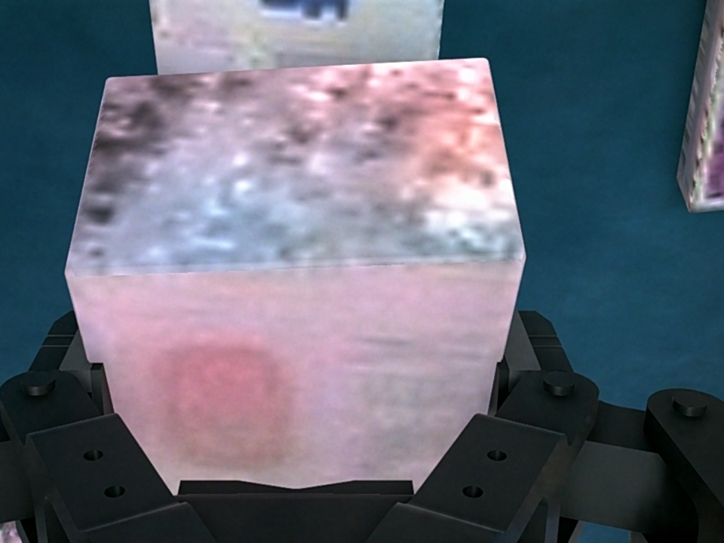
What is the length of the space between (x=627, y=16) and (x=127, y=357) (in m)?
0.214

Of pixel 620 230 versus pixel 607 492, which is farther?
pixel 620 230

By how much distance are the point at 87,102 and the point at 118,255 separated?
7.77 inches

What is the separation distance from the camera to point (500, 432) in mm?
143

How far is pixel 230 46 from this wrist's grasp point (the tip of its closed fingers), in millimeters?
62

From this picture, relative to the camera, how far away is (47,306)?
1.349 ft

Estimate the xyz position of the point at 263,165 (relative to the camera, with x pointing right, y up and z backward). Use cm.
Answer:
(-1.6, 1.7, -17.3)

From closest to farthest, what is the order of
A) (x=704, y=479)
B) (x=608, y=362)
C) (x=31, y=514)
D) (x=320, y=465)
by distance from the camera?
(x=704, y=479), (x=31, y=514), (x=320, y=465), (x=608, y=362)

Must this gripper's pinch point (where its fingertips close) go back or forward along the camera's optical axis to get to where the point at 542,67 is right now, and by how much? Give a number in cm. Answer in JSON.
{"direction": "forward", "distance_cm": 13.0}

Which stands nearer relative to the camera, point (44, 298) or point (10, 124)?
point (10, 124)

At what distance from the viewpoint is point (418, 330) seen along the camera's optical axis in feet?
0.553

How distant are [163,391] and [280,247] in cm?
3.6

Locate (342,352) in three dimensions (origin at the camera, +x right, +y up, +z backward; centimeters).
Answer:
(-0.3, -1.3, -17.2)

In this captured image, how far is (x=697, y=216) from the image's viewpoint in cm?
38.6

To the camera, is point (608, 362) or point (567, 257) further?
point (608, 362)

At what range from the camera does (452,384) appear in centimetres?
17.9

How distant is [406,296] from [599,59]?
19.9 centimetres

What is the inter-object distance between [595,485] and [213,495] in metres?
0.059

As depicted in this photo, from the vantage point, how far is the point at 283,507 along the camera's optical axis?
137mm

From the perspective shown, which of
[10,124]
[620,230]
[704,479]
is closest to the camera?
[704,479]

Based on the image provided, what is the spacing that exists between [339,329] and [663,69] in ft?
0.690

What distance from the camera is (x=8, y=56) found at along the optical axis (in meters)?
0.329

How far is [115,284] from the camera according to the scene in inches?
6.27

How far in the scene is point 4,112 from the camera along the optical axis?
0.345m

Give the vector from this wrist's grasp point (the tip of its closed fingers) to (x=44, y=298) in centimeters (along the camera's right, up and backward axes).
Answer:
(-11.0, 0.2, -20.0)

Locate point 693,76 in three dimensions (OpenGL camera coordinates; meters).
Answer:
(0.104, 0.061, -0.343)

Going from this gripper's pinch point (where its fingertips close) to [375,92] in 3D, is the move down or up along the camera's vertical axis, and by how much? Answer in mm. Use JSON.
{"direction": "up", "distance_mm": 42}
